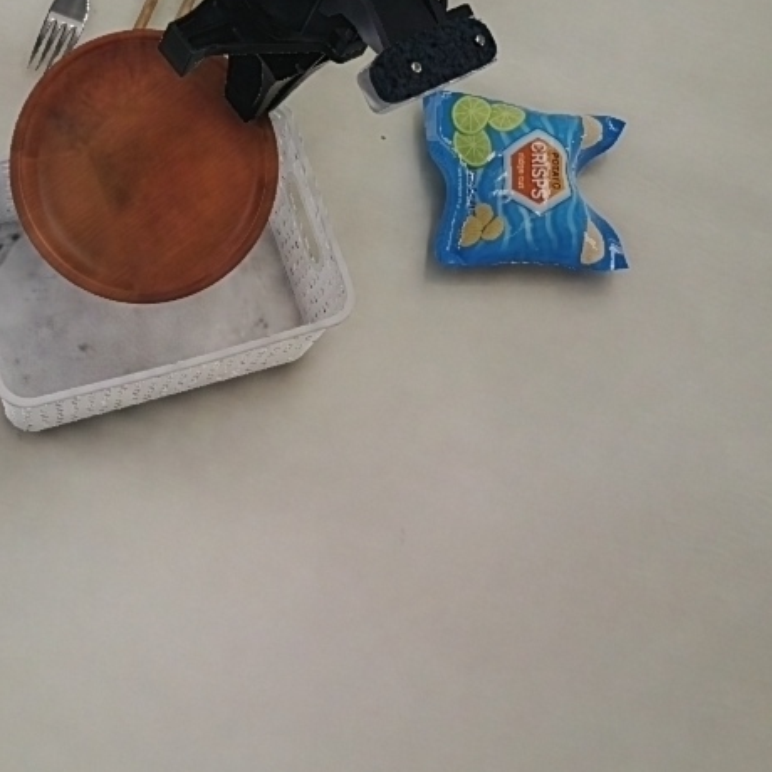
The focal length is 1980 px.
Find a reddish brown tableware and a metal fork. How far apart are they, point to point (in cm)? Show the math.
Reddish brown tableware: pixel (121, 126), depth ~ 107.1 cm
Metal fork: pixel (67, 7), depth ~ 126.4 cm
Offset in the image plane ~ 11.1 cm
Depth offset = 126.4 - 107.1 = 19.3 cm
Distance = sqrt(offset in the image plane**2 + depth offset**2) = sqrt(11.1**2 + 19.3**2) = 22.3 cm
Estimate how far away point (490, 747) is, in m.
1.17
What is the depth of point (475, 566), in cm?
120.4
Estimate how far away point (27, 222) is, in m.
1.07
